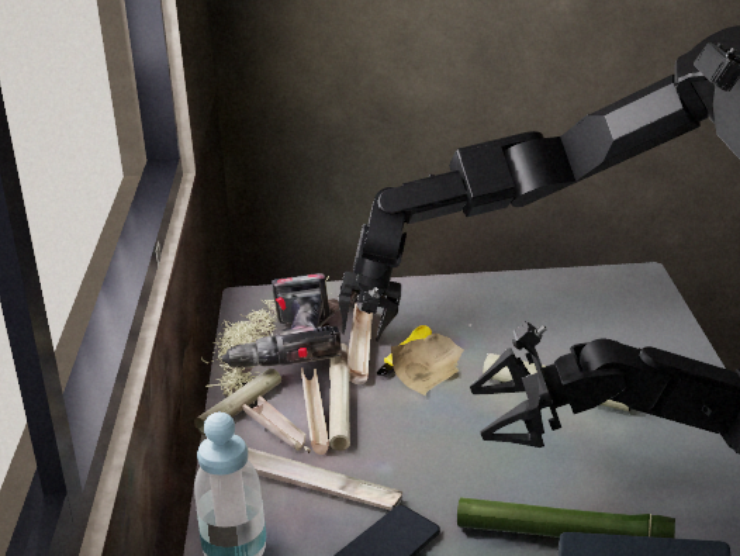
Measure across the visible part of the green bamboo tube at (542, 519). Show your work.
Real span ≈ 27.9 cm
Endpoints: (457, 512), (675, 532)
Span in the image = √((675 − 457)² + (532 − 512)²) = 219 px
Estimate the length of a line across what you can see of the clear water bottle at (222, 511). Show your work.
Real span ≈ 8.5 cm
Endpoints: (197, 515), (263, 507)
Span in the image = √((263 − 197)² + (515 − 507)²) = 66 px
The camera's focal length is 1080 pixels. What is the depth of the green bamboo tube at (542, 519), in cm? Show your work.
Depth = focal length × real span ÷ span in the image = 1080 × 27.9 ÷ 219 = 137.6 cm
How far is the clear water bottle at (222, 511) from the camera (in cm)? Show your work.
Depth = focal length × real span ÷ span in the image = 1080 × 8.5 ÷ 66 = 139.1 cm
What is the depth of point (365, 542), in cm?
143.9
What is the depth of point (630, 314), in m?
1.943
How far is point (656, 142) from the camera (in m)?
1.764
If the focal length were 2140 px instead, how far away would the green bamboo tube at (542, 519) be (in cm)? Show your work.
Depth = focal length × real span ÷ span in the image = 2140 × 27.9 ÷ 219 = 272.6 cm
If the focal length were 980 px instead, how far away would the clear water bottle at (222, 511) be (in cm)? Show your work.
Depth = focal length × real span ÷ span in the image = 980 × 8.5 ÷ 66 = 126.2 cm
